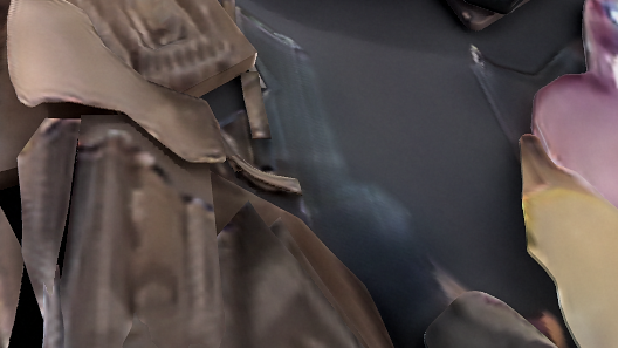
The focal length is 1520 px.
Q1. Which of point (132, 343) and point (151, 46) is at the front, depth-wise?
A1. point (132, 343)

Q2. what is distance between point (60, 35) and the brown ridged scrap near (139, 207)
(in m)
A2. 0.113

Q3. How much is the distance from point (95, 24) to point (29, 113)? (in m)
A3. 0.077

Q4. Estimate the camera's range to point (16, 340). (in m)
A4. 0.666

